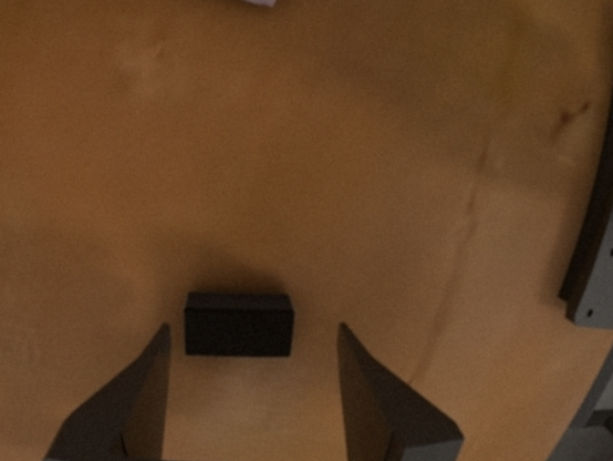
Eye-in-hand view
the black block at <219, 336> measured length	5.0 centimetres
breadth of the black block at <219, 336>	3.1 centimetres
